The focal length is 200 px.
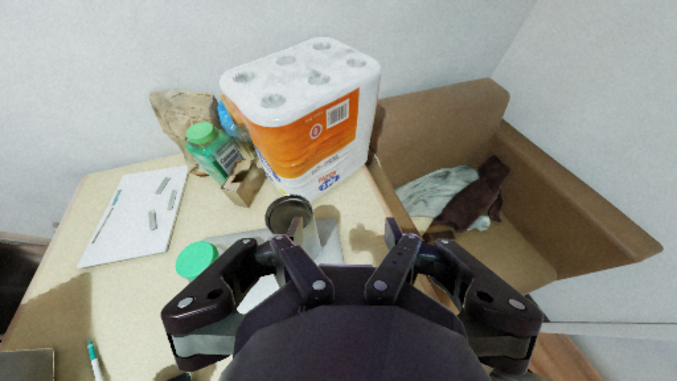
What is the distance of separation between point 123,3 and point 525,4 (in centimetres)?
115.4

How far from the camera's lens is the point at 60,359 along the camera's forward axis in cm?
39.2

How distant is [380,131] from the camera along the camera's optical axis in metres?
0.716

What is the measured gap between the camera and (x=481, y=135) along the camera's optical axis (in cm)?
86.2

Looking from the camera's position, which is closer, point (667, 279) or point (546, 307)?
point (667, 279)

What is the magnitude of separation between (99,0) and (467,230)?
1232mm

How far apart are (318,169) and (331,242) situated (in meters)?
0.187

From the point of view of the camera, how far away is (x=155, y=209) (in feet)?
1.850

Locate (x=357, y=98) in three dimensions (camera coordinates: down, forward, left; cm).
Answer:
(-20.1, 43.0, -4.2)

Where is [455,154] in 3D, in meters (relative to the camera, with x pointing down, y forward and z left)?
(-0.170, 0.917, -0.547)

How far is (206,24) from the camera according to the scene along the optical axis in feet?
1.530

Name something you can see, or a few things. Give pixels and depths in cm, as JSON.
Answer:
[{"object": "dark brown cloth", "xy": [485, 189], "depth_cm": 82.1}, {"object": "white rectangular slab", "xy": [151, 214], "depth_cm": 54.7}, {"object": "paper towel pack", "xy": [300, 131], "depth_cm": 37.9}, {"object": "grey shirt", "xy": [414, 196], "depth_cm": 84.0}, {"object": "small carton", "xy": [237, 188], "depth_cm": 51.4}]

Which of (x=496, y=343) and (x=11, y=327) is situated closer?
(x=496, y=343)

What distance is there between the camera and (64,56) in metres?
0.434

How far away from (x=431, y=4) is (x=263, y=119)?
25.32 inches

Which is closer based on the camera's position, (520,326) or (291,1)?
(520,326)

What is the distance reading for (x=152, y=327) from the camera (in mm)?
418

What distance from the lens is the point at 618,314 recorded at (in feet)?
2.327
